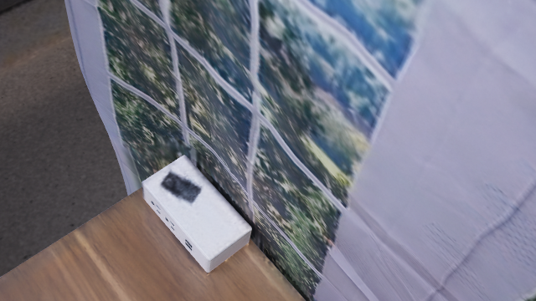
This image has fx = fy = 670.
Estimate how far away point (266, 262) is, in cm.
87.6
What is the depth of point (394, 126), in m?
0.451
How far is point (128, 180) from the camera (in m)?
1.241
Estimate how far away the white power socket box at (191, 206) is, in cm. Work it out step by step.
Actual span: about 14.6 cm
Edges: (160, 169), (232, 254)
Apparent span = sqrt((232 - 160)^2 + (254 - 169)^2) = 111 px
Depth = focal length * actual span / apparent span = 670 * 14.6 / 111 = 88.1 cm
